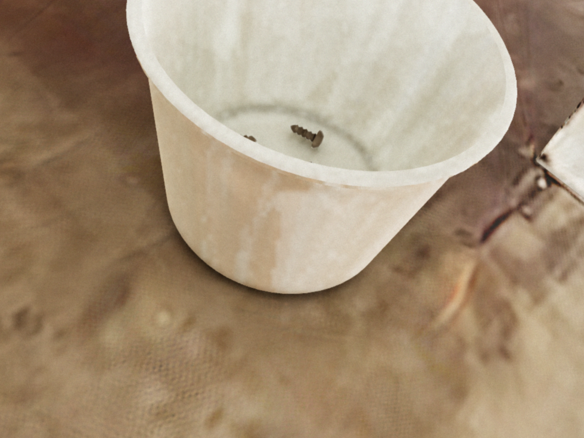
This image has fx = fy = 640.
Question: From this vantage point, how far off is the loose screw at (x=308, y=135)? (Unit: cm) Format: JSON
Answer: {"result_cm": 25.6}

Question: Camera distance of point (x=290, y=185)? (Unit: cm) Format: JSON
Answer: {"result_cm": 16.1}

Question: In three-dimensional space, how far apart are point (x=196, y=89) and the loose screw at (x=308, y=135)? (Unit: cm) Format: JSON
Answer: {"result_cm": 4.8}

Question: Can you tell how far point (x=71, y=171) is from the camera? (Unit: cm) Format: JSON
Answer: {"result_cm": 23.3}

